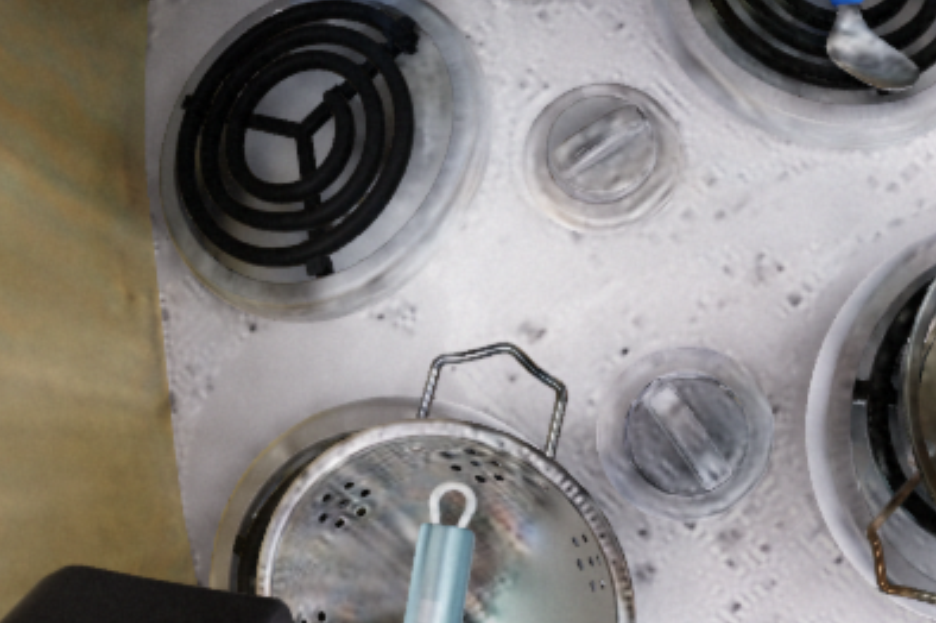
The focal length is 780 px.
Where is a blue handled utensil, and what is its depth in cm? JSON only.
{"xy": [858, 48], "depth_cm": 24.4}
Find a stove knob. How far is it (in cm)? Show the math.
Pixel: (697, 426)
Opposite edges: (687, 375), (687, 496)
Size in pixels = 496 − 375 = 121 px
Actual size ≈ 3.6 cm
Depth = focal length × actual size ÷ size in pixels = 780 × 3.6 ÷ 121 = 23.2 cm
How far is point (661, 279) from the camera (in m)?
0.250
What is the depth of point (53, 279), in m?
0.207
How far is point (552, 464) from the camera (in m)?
0.181
